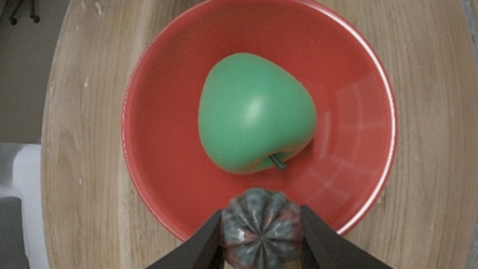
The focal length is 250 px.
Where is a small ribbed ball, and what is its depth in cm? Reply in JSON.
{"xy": [246, 235], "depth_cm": 9.6}
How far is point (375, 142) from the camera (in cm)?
13.8
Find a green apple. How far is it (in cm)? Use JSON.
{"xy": [263, 135], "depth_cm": 11.3}
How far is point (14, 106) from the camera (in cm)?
110.4
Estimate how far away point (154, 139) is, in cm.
14.9
